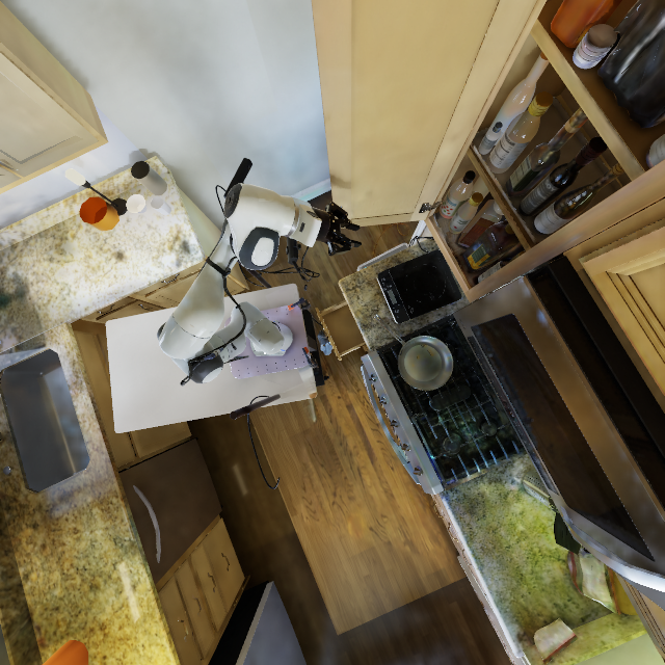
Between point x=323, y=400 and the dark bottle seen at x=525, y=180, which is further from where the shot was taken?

point x=323, y=400

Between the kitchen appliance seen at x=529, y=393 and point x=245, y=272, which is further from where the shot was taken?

point x=245, y=272

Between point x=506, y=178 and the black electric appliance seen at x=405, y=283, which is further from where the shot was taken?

the black electric appliance seen at x=405, y=283

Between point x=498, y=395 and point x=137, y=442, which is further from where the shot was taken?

point x=137, y=442

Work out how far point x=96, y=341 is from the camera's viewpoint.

about 1.81 meters

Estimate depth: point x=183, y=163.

about 1.74 meters

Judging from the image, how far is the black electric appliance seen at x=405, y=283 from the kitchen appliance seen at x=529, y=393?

about 0.85 meters

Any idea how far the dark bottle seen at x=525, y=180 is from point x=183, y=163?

about 1.90 meters

